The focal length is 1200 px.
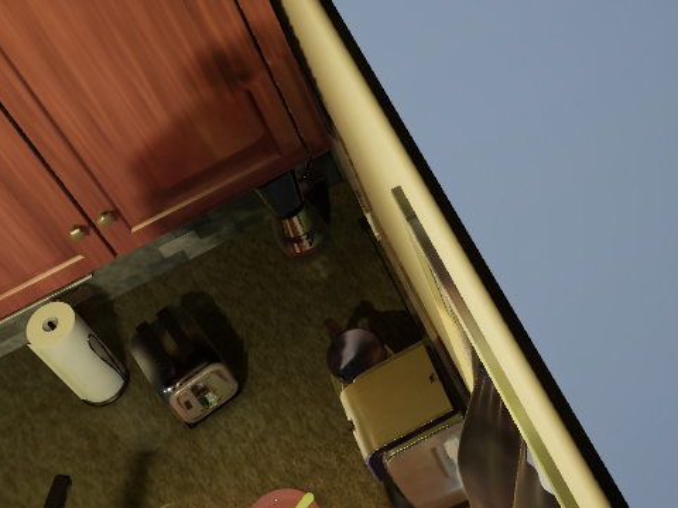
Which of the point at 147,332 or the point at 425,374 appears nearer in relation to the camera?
the point at 425,374

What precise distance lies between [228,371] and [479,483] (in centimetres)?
111.3

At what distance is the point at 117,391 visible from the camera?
2.899 m

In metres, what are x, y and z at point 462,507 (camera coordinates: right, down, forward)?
(0.257, 0.528, 2.503)

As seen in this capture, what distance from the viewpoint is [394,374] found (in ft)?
7.587

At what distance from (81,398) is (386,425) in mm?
965

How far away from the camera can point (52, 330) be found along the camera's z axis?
2.702 m

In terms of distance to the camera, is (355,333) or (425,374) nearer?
(425,374)

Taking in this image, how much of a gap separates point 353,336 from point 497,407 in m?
1.102

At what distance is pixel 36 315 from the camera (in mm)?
2741

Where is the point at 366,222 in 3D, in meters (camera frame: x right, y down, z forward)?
(0.063, -0.073, 2.752)

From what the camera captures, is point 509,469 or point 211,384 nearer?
point 509,469

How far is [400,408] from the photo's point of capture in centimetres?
227.1

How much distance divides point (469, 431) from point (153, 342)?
1280 mm

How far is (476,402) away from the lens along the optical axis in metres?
1.553

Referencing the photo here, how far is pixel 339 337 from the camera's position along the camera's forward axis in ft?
8.538

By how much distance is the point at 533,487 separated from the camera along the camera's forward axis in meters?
1.443
